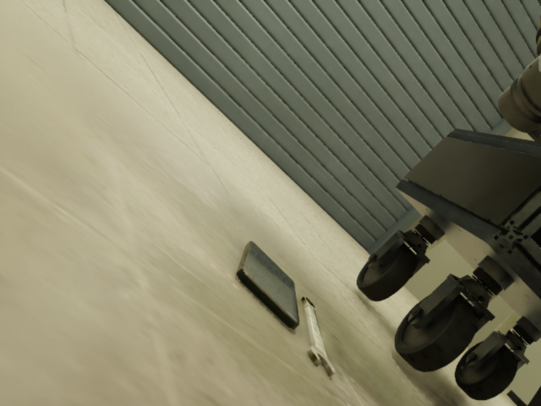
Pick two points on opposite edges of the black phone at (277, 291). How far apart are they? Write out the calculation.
Real span ≈ 8.2 cm
Endpoints: (241, 256), (298, 312)
Apparent span = √((298 - 241)² + (312 - 256)²) = 80 px
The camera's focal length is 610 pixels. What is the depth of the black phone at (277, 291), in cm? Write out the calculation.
Depth = focal length · real span / apparent span = 610 · 8.2 / 80 = 62.5 cm
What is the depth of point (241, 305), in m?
0.517
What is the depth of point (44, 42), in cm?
74.5
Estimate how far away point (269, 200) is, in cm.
138.0
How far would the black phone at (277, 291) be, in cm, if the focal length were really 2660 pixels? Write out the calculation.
Depth = focal length · real span / apparent span = 2660 · 8.2 / 80 = 272.6 cm
